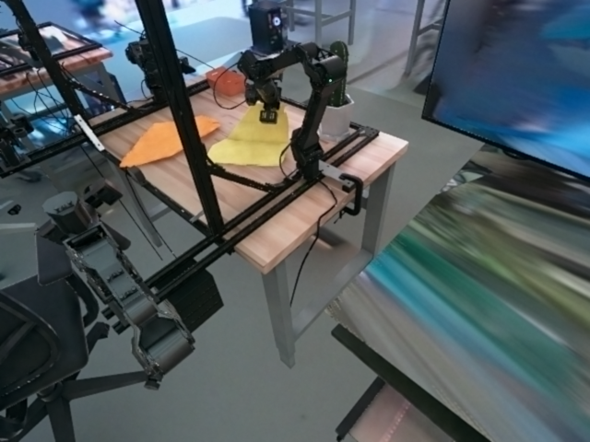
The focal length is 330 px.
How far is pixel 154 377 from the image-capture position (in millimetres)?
1446

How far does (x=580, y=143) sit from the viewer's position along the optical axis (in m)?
0.641

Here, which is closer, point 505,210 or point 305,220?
point 505,210

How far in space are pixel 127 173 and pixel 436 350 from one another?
1.149 meters

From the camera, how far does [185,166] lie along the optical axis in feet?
3.979

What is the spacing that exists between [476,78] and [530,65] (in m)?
0.103

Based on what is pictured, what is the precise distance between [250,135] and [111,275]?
32.36 inches

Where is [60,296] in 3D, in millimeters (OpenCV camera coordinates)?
(-868, 278, 1232)

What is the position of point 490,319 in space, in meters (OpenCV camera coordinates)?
(0.339, 0.170, 0.577)

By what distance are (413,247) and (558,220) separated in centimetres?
33.6

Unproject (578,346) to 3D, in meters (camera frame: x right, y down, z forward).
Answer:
(0.456, 0.203, 0.536)

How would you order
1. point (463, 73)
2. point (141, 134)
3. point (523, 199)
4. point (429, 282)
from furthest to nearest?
point (141, 134) → point (523, 199) → point (463, 73) → point (429, 282)

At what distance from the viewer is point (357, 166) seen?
116.0 centimetres

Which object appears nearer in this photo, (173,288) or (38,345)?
(173,288)

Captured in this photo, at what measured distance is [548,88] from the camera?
0.634 m

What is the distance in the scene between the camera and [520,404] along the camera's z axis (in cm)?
48.1

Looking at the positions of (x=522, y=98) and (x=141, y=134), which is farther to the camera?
(x=141, y=134)

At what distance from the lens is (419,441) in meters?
1.201

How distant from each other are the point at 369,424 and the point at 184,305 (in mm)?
885

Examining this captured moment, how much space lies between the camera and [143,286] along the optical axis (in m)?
0.817

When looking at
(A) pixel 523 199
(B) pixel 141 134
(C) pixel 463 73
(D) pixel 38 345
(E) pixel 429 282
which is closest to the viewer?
(E) pixel 429 282

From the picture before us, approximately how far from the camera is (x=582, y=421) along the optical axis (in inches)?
18.24

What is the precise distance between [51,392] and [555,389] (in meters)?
1.593
